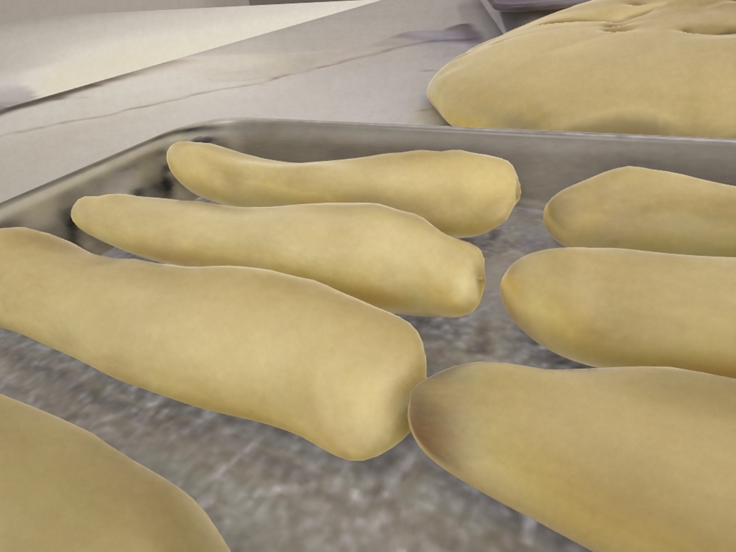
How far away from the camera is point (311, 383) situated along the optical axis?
77mm

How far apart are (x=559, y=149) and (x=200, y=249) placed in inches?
5.04

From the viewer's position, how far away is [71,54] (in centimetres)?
78.5

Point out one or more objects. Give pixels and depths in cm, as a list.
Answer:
- dough strip [251,331]: 8.8 cm

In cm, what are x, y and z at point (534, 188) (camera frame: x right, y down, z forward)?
(6.2, -3.2, 17.7)

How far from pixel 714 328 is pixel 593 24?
0.295 m

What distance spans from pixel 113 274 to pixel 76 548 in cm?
7.4

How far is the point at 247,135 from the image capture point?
232 mm

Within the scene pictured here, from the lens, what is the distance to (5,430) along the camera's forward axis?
64 mm

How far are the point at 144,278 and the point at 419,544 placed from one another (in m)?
0.079

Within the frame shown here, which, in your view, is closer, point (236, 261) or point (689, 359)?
point (689, 359)

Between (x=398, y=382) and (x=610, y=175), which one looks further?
(x=610, y=175)

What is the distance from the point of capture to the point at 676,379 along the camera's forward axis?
6.2 centimetres

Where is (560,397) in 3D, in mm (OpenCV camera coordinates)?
(25, 15, 60)

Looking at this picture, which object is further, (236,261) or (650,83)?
(650,83)

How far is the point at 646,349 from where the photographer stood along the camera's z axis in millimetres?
89

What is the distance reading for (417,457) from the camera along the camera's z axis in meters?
0.095

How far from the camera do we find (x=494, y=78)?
0.850ft
